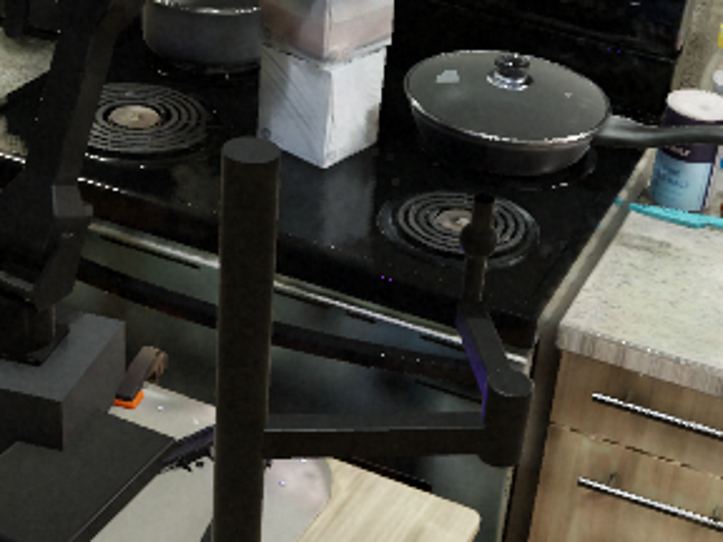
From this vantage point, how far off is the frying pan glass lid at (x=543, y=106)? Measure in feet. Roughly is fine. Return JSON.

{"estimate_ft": 6}

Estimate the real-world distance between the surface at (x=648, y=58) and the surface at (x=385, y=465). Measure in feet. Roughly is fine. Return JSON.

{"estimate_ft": 2}

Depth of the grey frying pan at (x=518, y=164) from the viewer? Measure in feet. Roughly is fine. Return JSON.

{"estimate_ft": 6}

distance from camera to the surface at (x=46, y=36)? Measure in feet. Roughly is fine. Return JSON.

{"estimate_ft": 7}

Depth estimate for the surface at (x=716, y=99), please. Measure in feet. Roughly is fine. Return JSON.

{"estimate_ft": 6}

